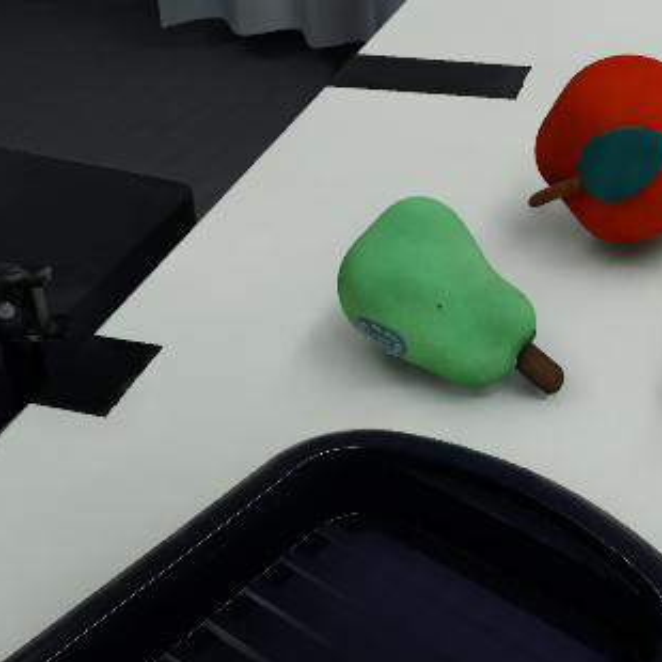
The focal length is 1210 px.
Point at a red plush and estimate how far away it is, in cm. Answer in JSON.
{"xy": [643, 148], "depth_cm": 49.9}
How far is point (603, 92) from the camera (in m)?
0.508
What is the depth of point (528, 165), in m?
0.623
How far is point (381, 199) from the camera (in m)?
0.602
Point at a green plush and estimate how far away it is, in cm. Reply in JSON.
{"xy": [440, 304], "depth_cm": 45.5}
